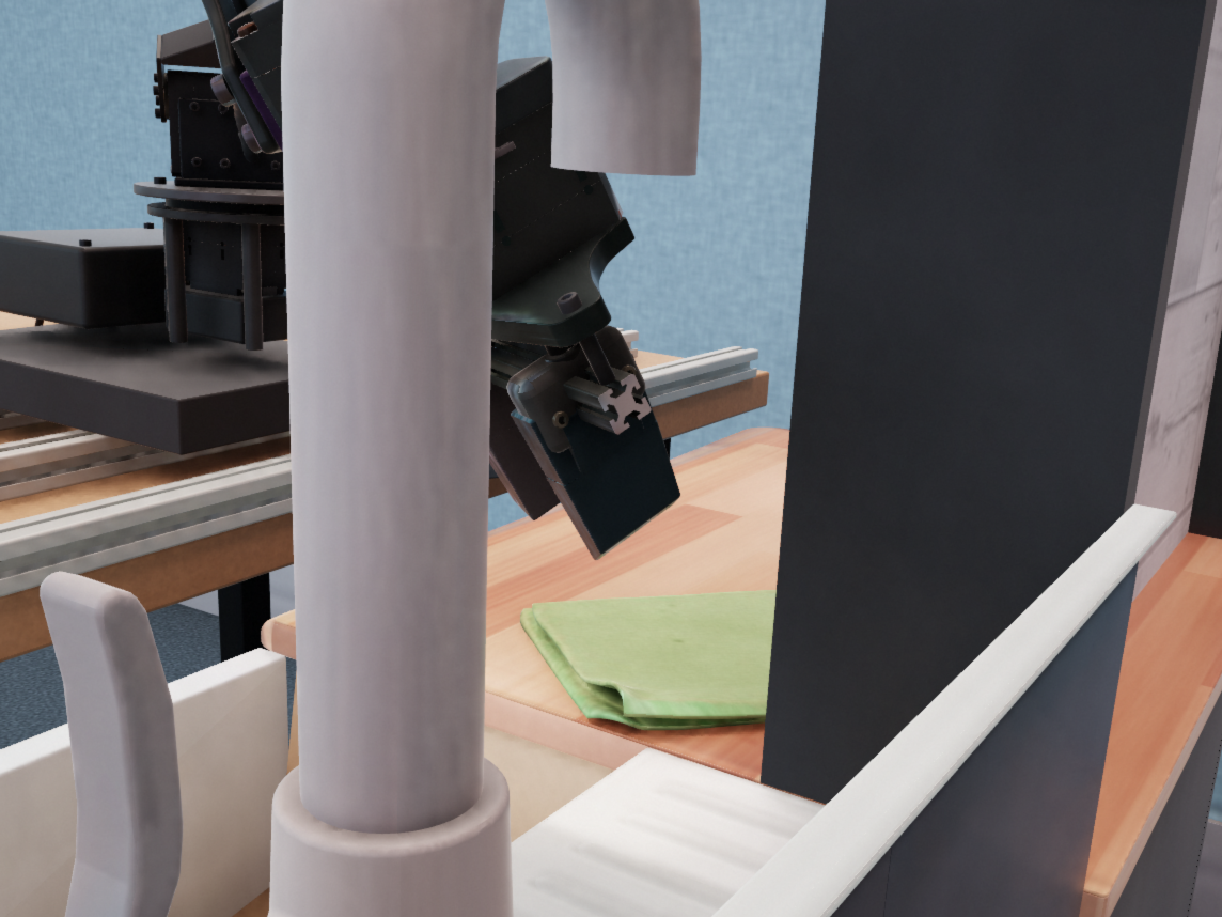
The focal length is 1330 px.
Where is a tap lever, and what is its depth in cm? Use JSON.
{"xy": [127, 773], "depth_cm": 15.4}
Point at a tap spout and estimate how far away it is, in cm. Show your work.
Pixel: (382, 128)
Edge pixels: (289, 412), (490, 418)
Apparent size = sqrt((490 - 289)^2 + (418 - 412)^2) = 201 px
Real size ≈ 2.7 cm
Distance = focal length * real size / apparent size = 1330 * 2.7 / 201 = 17.9 cm
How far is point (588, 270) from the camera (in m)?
0.296
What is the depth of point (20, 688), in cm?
164.9
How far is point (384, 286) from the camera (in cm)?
17.1
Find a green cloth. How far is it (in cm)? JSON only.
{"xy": [726, 684], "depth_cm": 42.8}
